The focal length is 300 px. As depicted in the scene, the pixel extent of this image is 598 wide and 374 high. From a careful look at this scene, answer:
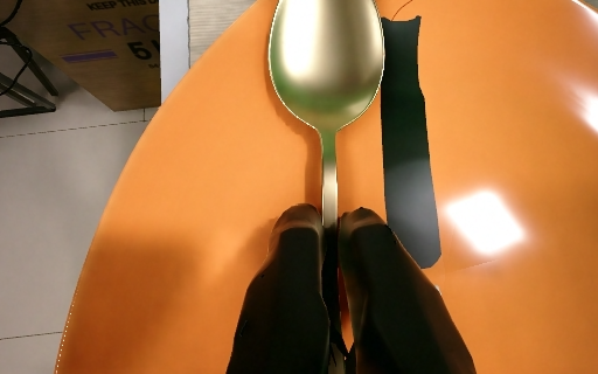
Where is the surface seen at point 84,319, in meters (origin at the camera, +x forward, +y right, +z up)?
(0.092, -0.065, -0.040)

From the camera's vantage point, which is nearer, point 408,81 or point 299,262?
point 299,262

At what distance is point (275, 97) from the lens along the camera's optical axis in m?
0.119

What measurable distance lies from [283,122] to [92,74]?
889 millimetres

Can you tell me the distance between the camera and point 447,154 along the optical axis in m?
0.112

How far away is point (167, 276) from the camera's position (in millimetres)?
102

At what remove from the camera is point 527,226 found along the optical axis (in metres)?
0.105

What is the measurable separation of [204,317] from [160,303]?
0.015 m

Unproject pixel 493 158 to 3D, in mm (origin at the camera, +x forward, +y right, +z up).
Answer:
(112, 72, 11)

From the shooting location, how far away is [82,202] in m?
0.895

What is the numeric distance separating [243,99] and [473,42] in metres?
0.095

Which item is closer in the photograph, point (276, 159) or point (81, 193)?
point (276, 159)

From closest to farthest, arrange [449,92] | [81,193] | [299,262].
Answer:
1. [299,262]
2. [449,92]
3. [81,193]

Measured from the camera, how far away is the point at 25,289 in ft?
2.751

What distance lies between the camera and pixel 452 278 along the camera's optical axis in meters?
0.102

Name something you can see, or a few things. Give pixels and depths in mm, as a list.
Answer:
- gold spoon (311,70): 120 mm

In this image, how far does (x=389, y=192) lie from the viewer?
110mm

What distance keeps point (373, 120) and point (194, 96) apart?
6.9 centimetres
